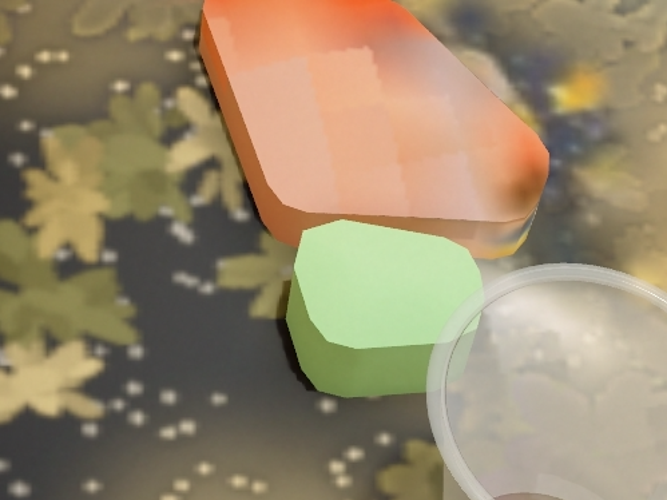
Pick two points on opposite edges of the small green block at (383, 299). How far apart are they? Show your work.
Real size ~ 4.2 cm
Edge pixels: (367, 395), (396, 228)
Size in the image = sqrt((396 - 367)**2 + (395 - 228)**2) = 169 px
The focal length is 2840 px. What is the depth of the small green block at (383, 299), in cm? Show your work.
Distance = focal length * real size / size in the image = 2840 * 4.2 / 169 = 70.6 cm
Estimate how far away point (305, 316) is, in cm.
65.5
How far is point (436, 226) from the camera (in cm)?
67.9
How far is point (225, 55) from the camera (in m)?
0.687
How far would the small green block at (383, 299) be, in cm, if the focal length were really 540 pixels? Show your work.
Distance = focal length * real size / size in the image = 540 * 4.2 / 169 = 13.4 cm
